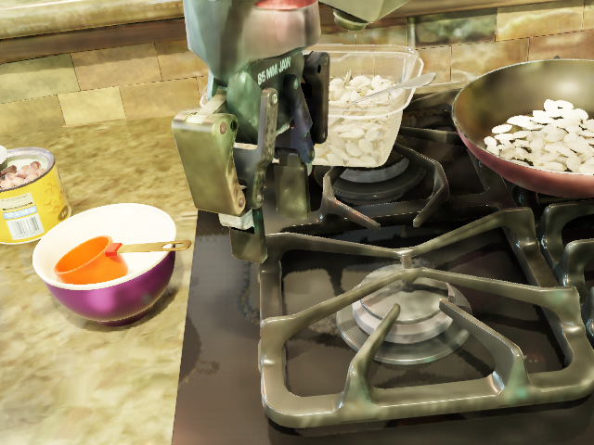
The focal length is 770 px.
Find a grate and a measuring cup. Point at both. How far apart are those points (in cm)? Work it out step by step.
Grate: pixel (391, 401), depth ~ 49.3 cm
Measuring cup: pixel (96, 253), depth ~ 65.0 cm
Offset in the image plane ~ 24.7 cm
Depth offset = 65.0 - 49.3 = 15.7 cm
Straight-line distance = sqrt(offset in the image plane**2 + depth offset**2) = sqrt(24.7**2 + 15.7**2) = 29.3 cm
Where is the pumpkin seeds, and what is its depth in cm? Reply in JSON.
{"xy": [546, 133], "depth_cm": 65.9}
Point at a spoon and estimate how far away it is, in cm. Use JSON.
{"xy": [420, 79], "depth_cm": 62.2}
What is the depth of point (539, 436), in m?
0.492
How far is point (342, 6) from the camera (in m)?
0.337
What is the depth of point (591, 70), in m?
0.714
